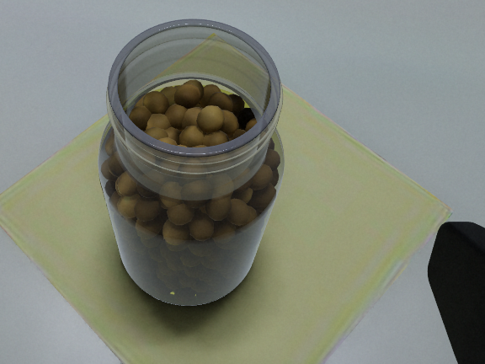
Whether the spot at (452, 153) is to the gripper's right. yes
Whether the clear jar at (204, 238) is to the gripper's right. yes
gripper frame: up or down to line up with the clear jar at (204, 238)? down
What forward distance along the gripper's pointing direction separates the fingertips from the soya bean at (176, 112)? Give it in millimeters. roughly 56 millimeters
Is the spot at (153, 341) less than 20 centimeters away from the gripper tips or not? yes
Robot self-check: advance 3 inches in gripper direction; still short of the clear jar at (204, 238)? no
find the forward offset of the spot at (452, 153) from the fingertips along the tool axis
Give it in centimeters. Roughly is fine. roughly 12 centimeters
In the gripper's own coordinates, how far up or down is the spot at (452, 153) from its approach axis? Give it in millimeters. down by 41 millimeters
